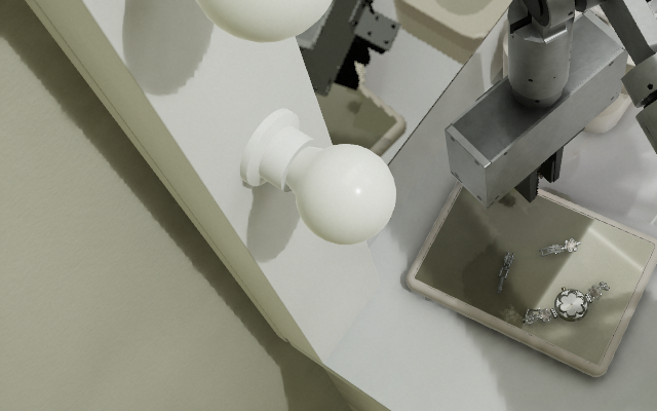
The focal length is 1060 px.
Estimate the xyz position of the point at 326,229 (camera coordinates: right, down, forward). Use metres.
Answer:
(-0.001, 0.013, 0.570)

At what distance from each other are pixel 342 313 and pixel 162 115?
448 millimetres

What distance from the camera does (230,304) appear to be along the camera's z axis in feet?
2.802

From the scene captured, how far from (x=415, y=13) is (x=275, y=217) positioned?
20.4 centimetres

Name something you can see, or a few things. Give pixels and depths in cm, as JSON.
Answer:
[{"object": "small silver bracelet link", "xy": [556, 248], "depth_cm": 92.9}, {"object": "silver watch", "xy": [567, 307], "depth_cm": 90.7}]

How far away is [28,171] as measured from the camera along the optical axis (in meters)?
0.534

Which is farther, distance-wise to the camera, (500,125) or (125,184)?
(500,125)

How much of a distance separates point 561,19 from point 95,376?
0.383 metres

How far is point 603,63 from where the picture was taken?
767 mm

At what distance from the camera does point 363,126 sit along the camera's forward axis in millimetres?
813

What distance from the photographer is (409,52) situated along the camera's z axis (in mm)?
808

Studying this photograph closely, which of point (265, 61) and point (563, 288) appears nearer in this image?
point (265, 61)

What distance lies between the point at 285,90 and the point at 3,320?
20.1cm

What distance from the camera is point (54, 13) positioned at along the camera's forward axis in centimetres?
44.8

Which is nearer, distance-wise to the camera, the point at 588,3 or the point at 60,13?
the point at 60,13

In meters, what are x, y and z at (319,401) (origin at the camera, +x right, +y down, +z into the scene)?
(-0.010, 0.229, 1.245)

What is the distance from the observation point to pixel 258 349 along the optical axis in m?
0.967

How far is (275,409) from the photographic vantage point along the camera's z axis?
1.112 meters
